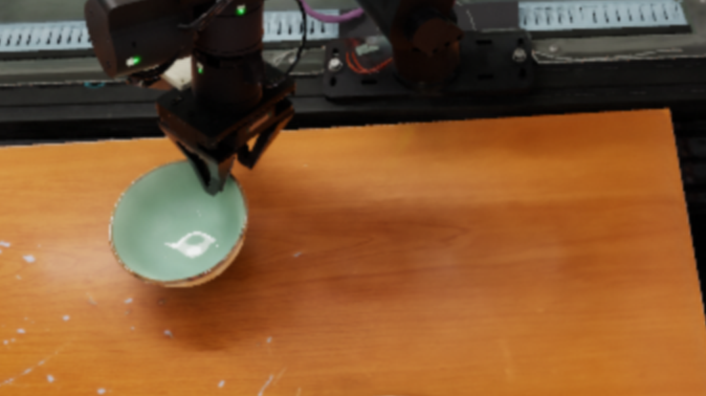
Between the spot at (364, 236) and the light green bowl at (175, 205), how far is it? Round it. Say it as you would aloud.
=> seventeen centimetres
What's the depth of the spot at (23, 37) in this frame? Round it. Say it as you would aloud.
=> one hundred three centimetres
The spot at (213, 163) vs the spot at (651, 50): is the first one nearer the camera?
=> yes
i need the depth for the light green bowl at (175, 205)
Round it. Say it as you would aloud.
=> eighty-seven centimetres
What distance separates the spot at (364, 236) from the camera? Round it. Say it as you would aloud.
=> eighty-five centimetres
Estimate the camera's range to the spot at (322, 343). Round it. Say it as you would aloud.
=> eighty-one centimetres
Estimate how far from the lens the spot at (429, 274) is. Round it. Say it as you would aloud.
=> eighty-three centimetres
What's the z-distance of the spot at (136, 232) from the camera? Round it. Say it as you would aloud.
=> eighty-five centimetres
